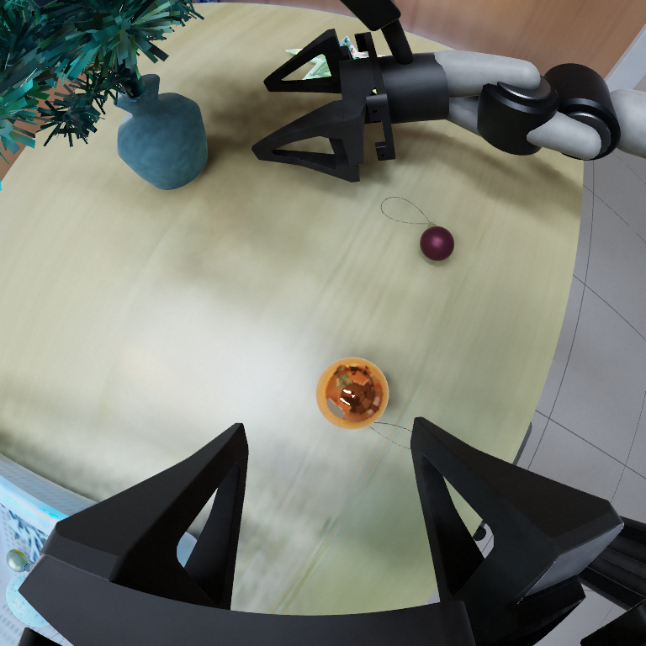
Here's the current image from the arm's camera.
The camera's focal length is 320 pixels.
In the gripper's frame, the burgundy ball ornament at (436, 240) sits relative to its pointing line, up or down, at 0.052 m up.
Depth aside, aligning with point (447, 94) needs a move of 0.086 m right and 0.160 m up.
The lateral correction needed for the burgundy ball ornament at (436, 240) is to the right.
With respect to the fingers, the copper ball ornament at (362, 399) is located on the right.
